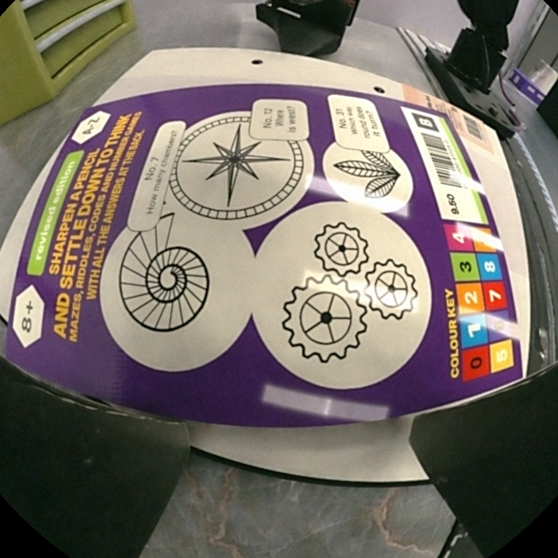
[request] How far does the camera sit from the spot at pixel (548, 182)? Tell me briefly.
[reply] 14.7 centimeters.
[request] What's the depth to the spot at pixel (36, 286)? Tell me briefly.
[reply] 6.3 centimeters.
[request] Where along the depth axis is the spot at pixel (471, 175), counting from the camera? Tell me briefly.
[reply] 8.0 centimeters or so.
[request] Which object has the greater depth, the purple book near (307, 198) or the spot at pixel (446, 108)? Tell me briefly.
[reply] I'd go with the spot at pixel (446, 108).
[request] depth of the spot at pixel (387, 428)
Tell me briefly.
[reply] Roughly 7.7 centimeters.
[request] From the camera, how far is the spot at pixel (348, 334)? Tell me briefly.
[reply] 6.3 centimeters or so.
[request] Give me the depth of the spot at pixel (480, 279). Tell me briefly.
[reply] That's 6.8 centimeters.
